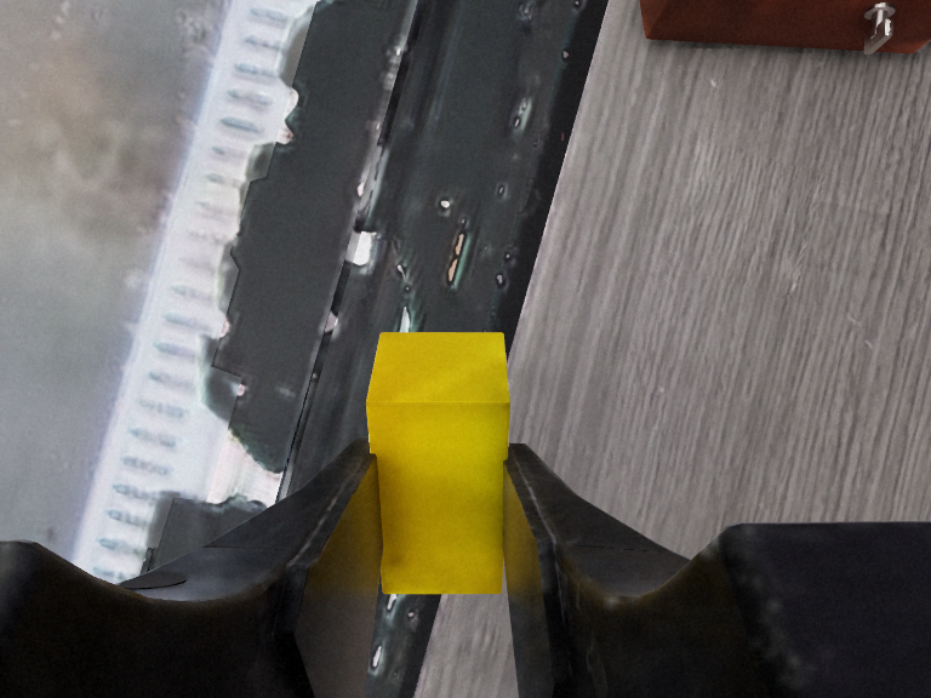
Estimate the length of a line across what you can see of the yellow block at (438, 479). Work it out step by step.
True span ~ 5.5 cm
Edges: (438, 332), (438, 593)
Span in the image = 593 - 332 = 261 px
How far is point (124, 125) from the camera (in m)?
0.268
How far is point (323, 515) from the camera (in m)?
0.096
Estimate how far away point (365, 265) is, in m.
0.262
